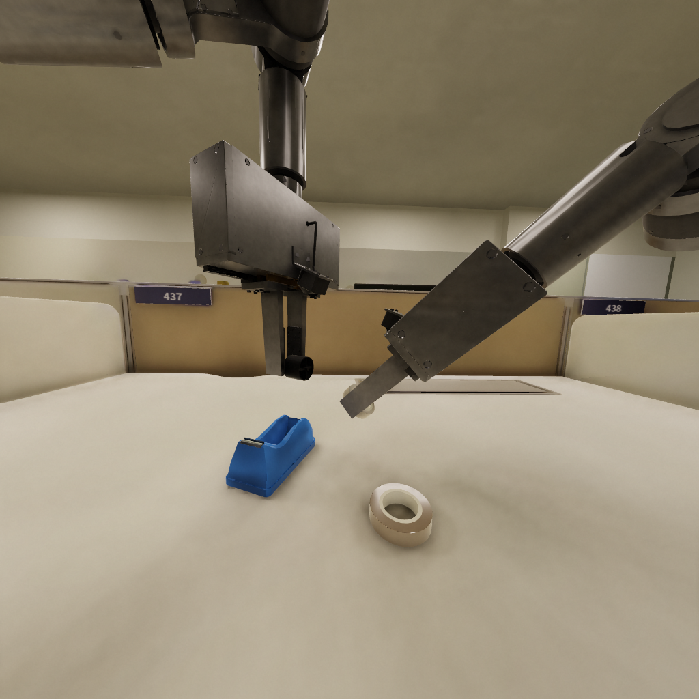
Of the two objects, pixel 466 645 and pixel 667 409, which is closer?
pixel 466 645

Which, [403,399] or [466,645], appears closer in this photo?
[466,645]

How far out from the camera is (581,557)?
16.4cm

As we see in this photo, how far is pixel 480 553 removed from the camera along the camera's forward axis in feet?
0.540

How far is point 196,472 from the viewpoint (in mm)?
245

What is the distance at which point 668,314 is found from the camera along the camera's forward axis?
51.1 centimetres

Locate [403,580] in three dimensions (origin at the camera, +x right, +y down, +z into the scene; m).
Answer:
(0.036, 0.151, 0.147)

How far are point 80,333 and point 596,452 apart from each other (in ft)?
3.418

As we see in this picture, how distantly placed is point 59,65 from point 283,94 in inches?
6.11

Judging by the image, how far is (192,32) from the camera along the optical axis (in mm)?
168

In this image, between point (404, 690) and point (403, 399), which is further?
point (403, 399)

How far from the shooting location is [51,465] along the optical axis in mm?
251

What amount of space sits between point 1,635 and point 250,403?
33.4 centimetres

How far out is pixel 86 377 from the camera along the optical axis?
567 mm

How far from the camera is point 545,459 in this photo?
282 millimetres

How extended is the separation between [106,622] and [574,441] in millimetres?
506

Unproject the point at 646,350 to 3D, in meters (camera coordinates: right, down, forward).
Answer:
(0.725, 0.002, 0.546)
